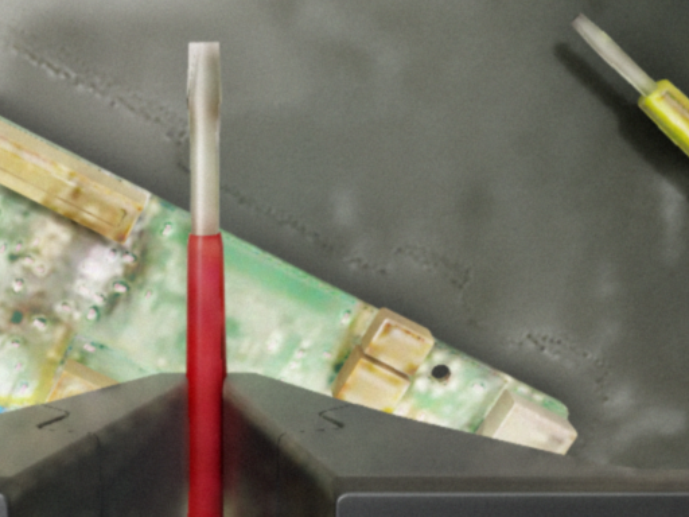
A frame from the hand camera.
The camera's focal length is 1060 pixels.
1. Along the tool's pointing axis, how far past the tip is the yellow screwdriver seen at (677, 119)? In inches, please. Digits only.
1.8
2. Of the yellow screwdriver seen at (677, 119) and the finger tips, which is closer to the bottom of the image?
the finger tips
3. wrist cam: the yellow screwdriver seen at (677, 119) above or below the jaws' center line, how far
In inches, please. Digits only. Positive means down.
-1.1
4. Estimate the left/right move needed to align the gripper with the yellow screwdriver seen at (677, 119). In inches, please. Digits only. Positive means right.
+2.9
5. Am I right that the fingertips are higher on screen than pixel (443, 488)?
yes
